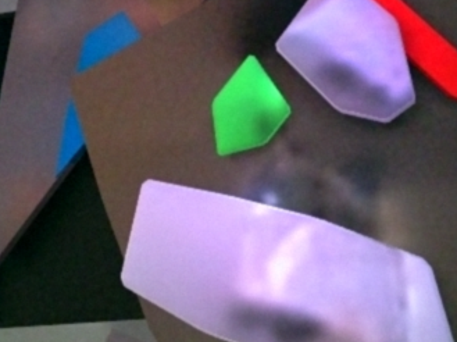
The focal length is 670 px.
Q1. Give me the width of the white faceted chunk at [350, 50], please. Give it in cm. Round it.
A1. approx. 7 centimeters

Q2. Along its longest axis, how long is the white faceted chunk at [350, 50] in cm? Round it.
A2. approx. 9 centimeters

